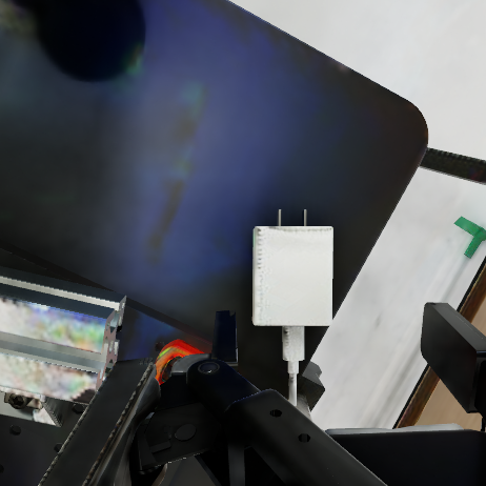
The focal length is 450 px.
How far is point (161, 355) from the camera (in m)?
0.223
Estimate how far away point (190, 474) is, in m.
0.260
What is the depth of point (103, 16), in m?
0.216
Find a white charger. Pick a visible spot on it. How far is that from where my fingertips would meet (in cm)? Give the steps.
Where the fingertips would meet: at (325, 322), depth ≈ 17.2 cm
White charger: at (299, 274), depth ≈ 21.3 cm
Forward = object depth − fingertip depth = 21.3 − 17.2 = 4.1 cm
Right of the fingertips ≈ -0.5 cm
Down from the fingertips ≈ -1.7 cm
Distance = √(forward² + right² + down²) = √(4.1² + (-0.5)² + (-1.7)²) = 4.5 cm
